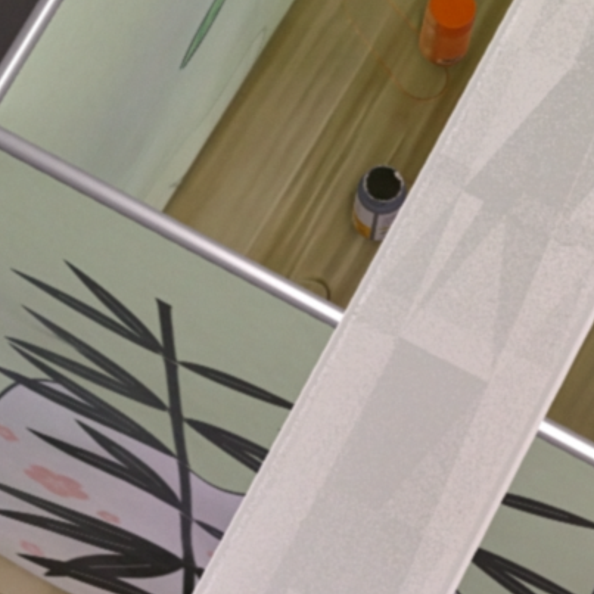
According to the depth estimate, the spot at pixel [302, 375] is 291 centimetres from the camera.
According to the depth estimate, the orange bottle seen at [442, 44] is 394 centimetres from the camera.
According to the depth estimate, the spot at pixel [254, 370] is 297 centimetres from the camera.
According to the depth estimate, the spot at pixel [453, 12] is 390 centimetres from the camera.
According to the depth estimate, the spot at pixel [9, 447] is 347 centimetres from the camera.
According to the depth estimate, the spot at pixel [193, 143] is 387 centimetres from the camera.
